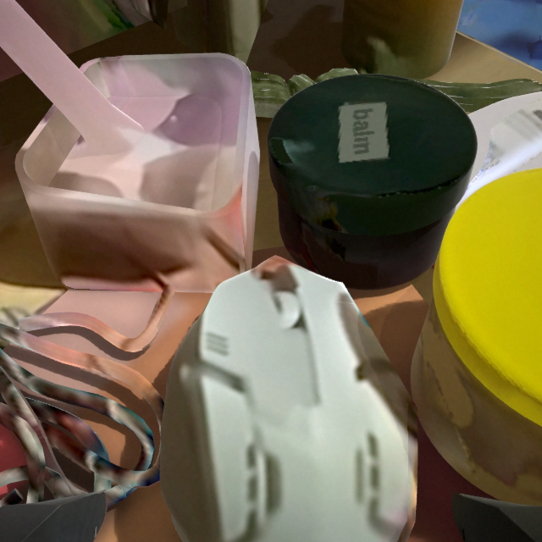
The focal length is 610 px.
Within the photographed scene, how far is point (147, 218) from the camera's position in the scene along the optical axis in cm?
22.9

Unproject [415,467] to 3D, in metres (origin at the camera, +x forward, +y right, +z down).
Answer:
(0.187, 0.044, 0.060)

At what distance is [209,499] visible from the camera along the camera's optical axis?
0.535 feet

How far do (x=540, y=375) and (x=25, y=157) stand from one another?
19.4 centimetres

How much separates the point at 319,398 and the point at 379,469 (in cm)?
2.6

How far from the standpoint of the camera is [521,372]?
6.02 inches

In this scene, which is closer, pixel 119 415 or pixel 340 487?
pixel 340 487

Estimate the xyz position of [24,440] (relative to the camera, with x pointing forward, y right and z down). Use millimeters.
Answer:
(192, -78, 54)

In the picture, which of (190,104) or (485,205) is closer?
(485,205)

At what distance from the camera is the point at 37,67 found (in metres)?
0.222

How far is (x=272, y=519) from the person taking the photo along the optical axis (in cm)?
16.0

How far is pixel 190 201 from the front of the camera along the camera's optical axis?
25.3 cm

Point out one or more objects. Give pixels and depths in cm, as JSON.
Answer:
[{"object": "pink container", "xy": [171, 214], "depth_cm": 22.7}, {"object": "white computer mouse", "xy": [318, 442], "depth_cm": 17.2}]

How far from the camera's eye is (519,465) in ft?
0.595

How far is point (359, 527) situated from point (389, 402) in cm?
4.0

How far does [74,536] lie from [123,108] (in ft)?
0.671

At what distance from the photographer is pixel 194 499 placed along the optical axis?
164 mm

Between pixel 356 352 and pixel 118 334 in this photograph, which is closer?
pixel 356 352
